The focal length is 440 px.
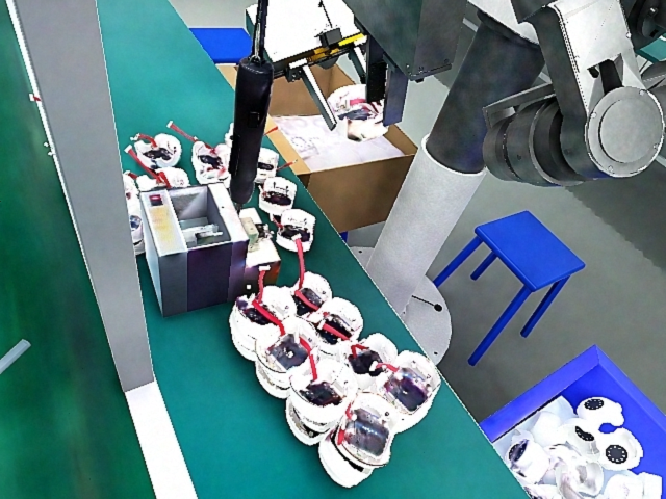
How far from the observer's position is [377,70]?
507 millimetres

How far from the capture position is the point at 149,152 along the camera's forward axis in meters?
0.911

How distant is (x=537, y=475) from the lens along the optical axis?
0.796 meters

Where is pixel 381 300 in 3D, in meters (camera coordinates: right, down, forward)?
(0.088, 0.094, 0.808)

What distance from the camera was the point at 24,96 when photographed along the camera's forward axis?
3.147ft

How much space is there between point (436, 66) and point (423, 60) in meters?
0.018

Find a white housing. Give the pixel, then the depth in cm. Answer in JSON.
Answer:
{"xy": [373, 430], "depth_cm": 56.7}

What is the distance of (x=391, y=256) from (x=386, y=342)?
1.639ft

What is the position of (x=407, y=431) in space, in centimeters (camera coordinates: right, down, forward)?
(11.0, 27.0, 65.4)

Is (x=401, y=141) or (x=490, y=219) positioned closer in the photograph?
(x=401, y=141)

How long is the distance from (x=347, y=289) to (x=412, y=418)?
28.2 cm

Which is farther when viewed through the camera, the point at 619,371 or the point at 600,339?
the point at 600,339

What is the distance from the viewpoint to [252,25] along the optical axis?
1.934ft

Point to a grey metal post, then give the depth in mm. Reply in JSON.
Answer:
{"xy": [82, 132], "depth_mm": 308}

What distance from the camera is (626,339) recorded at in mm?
1974

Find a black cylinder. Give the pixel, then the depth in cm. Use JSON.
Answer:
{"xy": [251, 94], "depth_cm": 51.0}

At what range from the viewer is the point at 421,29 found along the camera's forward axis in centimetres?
36.2

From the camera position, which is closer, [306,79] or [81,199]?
[81,199]

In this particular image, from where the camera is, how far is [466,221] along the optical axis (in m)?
2.273

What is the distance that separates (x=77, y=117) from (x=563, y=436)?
1.024m
